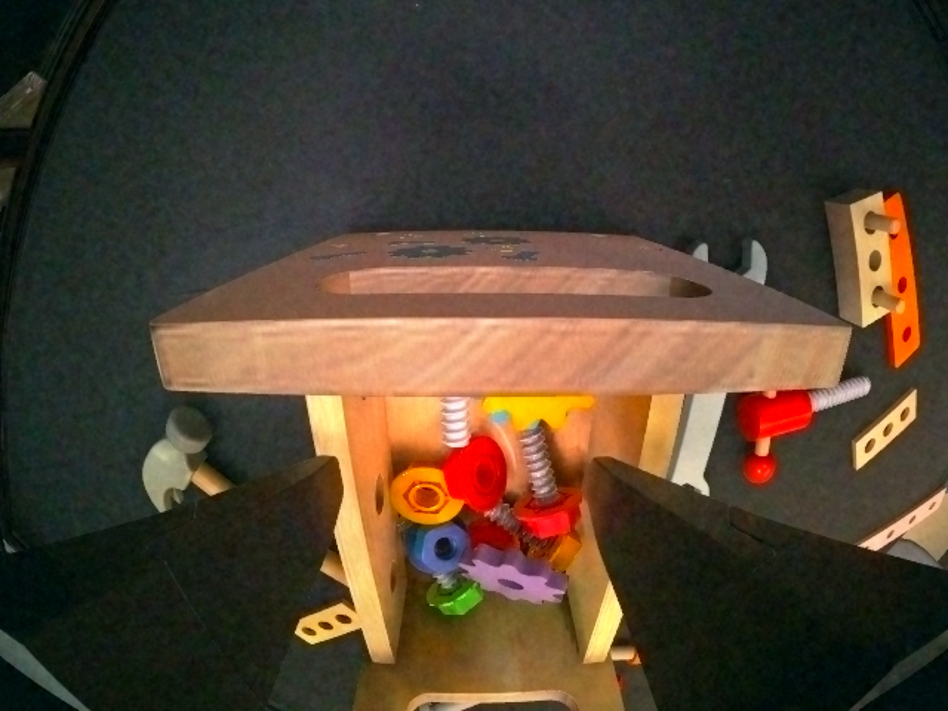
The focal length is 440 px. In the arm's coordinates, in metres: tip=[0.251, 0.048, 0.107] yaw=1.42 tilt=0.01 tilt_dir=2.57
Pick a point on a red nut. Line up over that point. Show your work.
Red nut: pixel (485, 461)
Going straight down, the gripper lands at: (468, 332)
Error right in the picture ≈ 0.007 m
Error up in the picture ≈ -0.057 m
Picture right, in the arm's axes = (cos(yaw), sin(yaw)) = (cos(1.42), sin(1.42)) = (0.150, 0.989)
Picture up, in the arm's axes = (-sin(yaw), cos(yaw)) = (-0.989, 0.150)
Move = error right × picture right + error up × picture up = 0.007 × (0.150, 0.989) + (-0.057) × (-0.989, 0.150) = (0.057, -0.002) m
New position = tip + move = (0.251, 0.048) + (0.057, -0.002) = (0.308, 0.046) m
Distance to move = √(0.057² + (-0.002)²) = 0.057 m
Lined up before the move (within 0.02 m)? 0.057 ≥ 0.02, so no
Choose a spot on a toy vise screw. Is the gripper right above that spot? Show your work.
Toy vise screw: pixel (757, 414)
Going straight down, the gripper lands at: (468, 332)
Error right in the picture ≈ 0.142 m
Error up in the picture ≈ -0.039 m
Picture right, in the arm's axes = (cos(yaw), sin(yaw)) = (cos(1.42), sin(1.42)) = (0.150, 0.989)
Picture up, in the arm's axes = (-sin(yaw), cos(yaw)) = (-0.989, 0.150)
Move = error right × picture right + error up × picture up = 0.142 × (0.150, 0.989) + (-0.039) × (-0.989, 0.150) = (0.060, 0.135) m
New position = tip + move = (0.251, 0.048) + (0.060, 0.135) = (0.311, 0.183) m
Distance to move = √(0.060² + 0.135²) = 0.148 m
Lined up (within 0.02 m)? 0.148 ≥ 0.02, so no
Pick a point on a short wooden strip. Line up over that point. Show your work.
Short wooden strip: pixel (893, 422)
Going straight down, the gripper lands at: (468, 332)
Error right in the picture ≈ 0.301 m
Error up in the picture ≈ -0.066 m
Picture right, in the arm's axes = (cos(yaw), sin(yaw)) = (cos(1.42), sin(1.42)) = (0.150, 0.989)
Picture up, in the arm's axes = (-sin(yaw), cos(yaw)) = (-0.989, 0.150)
Move = error right × picture right + error up × picture up = 0.301 × (0.150, 0.989) + (-0.066) × (-0.989, 0.150) = (0.110, 0.288) m
New position = tip + move = (0.251, 0.048) + (0.110, 0.288) = (0.361, 0.336) m
Distance to move = √(0.110² + 0.288²) = 0.308 m
Lined up before the move (within 0.02 m)? 0.308 ≥ 0.02, so no
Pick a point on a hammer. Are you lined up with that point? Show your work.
Hammer: pixel (160, 462)
Going straight down, the gripper lands at: (468, 332)
Error right in the picture ≈ -0.169 m
Error up in the picture ≈ -0.067 m
Picture right, in the arm's axes = (cos(yaw), sin(yaw)) = (cos(1.42), sin(1.42)) = (0.150, 0.989)
Picture up, in the arm's axes = (-sin(yaw), cos(yaw)) = (-0.989, 0.150)
Move = error right × picture right + error up × picture up = -0.169 × (0.150, 0.989) + (-0.067) × (-0.989, 0.150) = (0.041, -0.177) m
New position = tip + move = (0.251, 0.048) + (0.041, -0.177) = (0.292, -0.129) m
Distance to move = √(0.041² + (-0.177)²) = 0.182 m
Lined up (within 0.02 m)? 0.182 ≥ 0.02, so no
